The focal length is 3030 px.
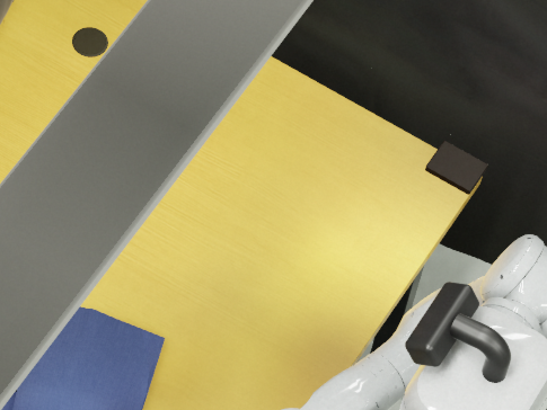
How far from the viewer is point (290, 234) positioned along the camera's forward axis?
15.684 ft

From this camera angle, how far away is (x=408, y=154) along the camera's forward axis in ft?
16.027

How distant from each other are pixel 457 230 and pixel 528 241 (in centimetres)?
139.7

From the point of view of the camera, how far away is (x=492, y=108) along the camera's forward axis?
529.3 cm

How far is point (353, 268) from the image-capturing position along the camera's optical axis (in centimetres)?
476.0

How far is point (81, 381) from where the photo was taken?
455.8 cm

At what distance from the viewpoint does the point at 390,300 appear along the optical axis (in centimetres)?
473.7

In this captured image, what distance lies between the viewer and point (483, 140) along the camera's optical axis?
5375 millimetres

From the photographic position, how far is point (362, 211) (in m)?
4.819

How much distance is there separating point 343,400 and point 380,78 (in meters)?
1.138

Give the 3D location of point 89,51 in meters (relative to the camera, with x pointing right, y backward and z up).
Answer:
(-0.299, -4.922, 0.250)

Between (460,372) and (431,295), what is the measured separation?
0.430 m

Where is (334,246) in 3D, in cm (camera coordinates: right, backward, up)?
(9.6, -477.8, -6.5)

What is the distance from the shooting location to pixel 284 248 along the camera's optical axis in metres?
4.766

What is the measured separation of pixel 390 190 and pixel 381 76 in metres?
0.589

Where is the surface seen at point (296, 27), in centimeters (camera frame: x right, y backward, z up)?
(4.0, -543.8, 31.9)
